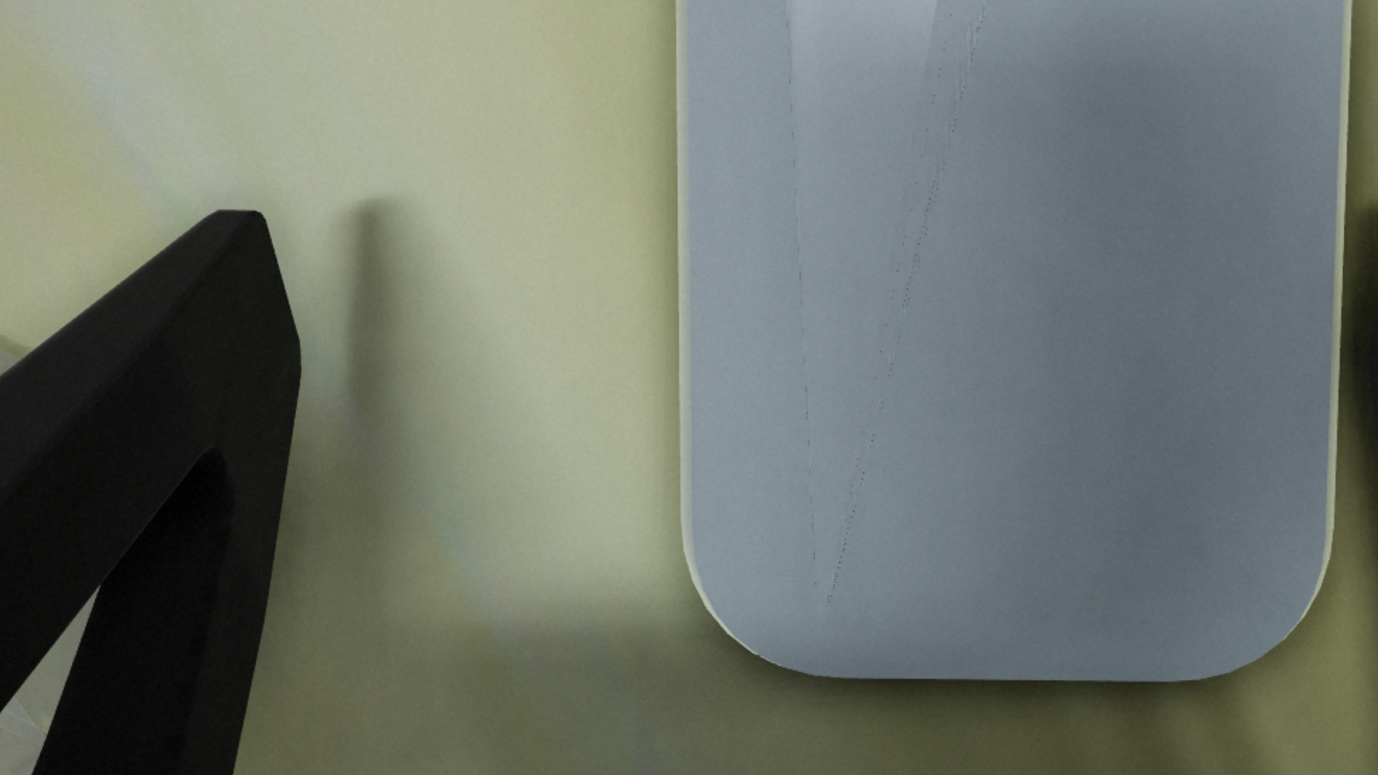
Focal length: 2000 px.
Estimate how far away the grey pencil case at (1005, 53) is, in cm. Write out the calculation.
Real size ≈ 4.3 cm
Edges: (676, 53), (1349, 53)
Size in the image = 1349 - 676 = 673 px
Depth = focal length · real size / size in the image = 2000 · 4.3 / 673 = 12.8 cm
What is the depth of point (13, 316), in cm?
14.7
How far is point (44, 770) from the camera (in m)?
0.110
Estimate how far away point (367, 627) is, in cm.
14.9
